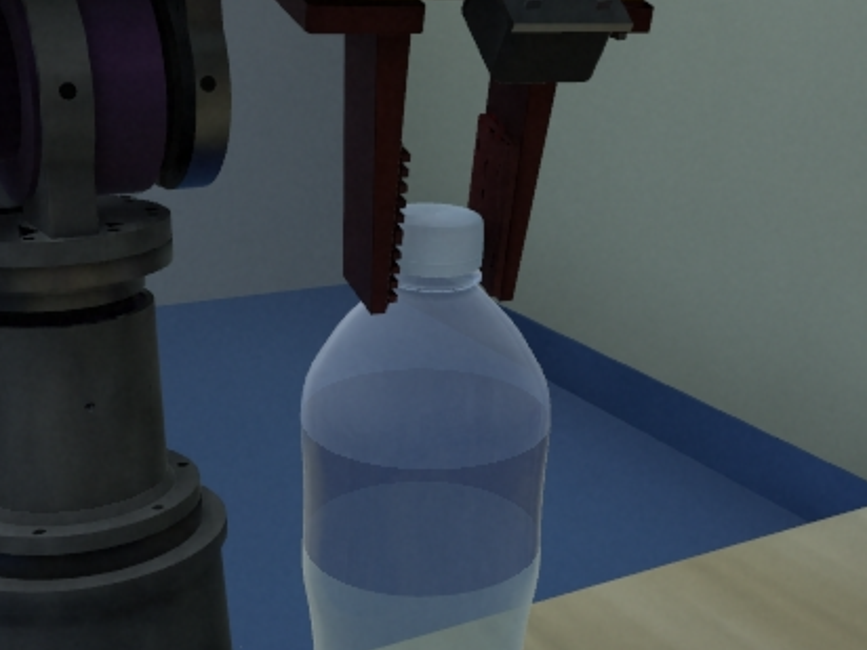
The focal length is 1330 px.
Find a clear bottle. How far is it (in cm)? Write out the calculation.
Position in the image: (447, 543)
Opposite edges: (305, 582), (536, 582)
Size in pixels = 536 - 305 = 231 px
Actual size ≈ 6.3 cm
Depth = focal length * actual size / size in pixels = 1330 * 6.3 / 231 = 36.3 cm
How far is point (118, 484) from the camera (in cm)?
69.6
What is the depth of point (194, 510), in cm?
73.2
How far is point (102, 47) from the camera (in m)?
0.621
